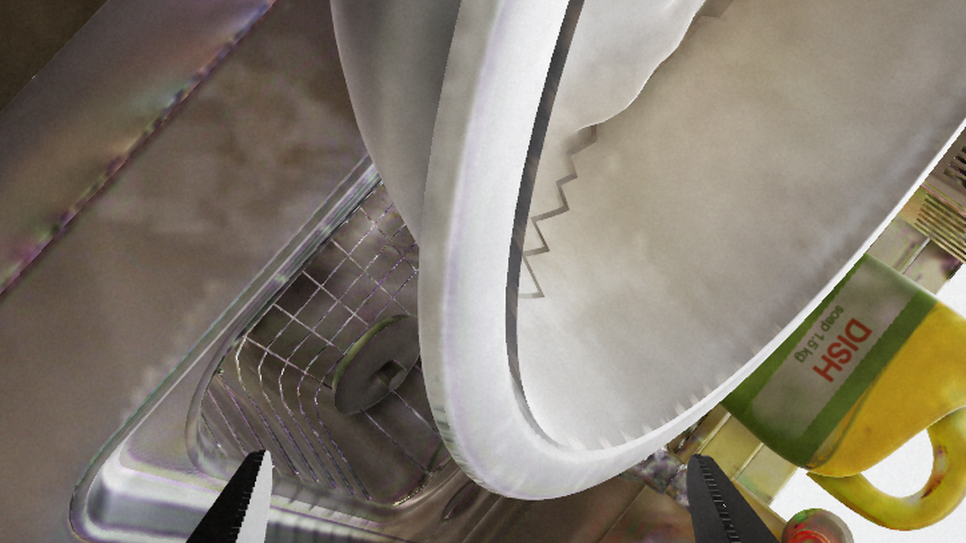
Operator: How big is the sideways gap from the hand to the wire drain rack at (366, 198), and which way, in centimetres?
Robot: Roughly 3.5 centimetres to the left for the wire drain rack at (366, 198).
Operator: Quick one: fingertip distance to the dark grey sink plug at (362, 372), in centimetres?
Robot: I'd put it at 43.8 centimetres.
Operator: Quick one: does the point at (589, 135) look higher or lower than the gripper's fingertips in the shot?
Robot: The point at (589, 135) is higher in the shot.
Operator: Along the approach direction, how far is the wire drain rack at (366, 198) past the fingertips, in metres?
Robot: Around 0.201 metres to go.
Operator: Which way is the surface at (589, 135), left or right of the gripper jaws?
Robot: Looks like right.
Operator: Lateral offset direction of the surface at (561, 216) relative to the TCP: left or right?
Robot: Right for the surface at (561, 216).
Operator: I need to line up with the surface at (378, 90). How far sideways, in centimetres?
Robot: Estimate: 1.8 centimetres to the left.
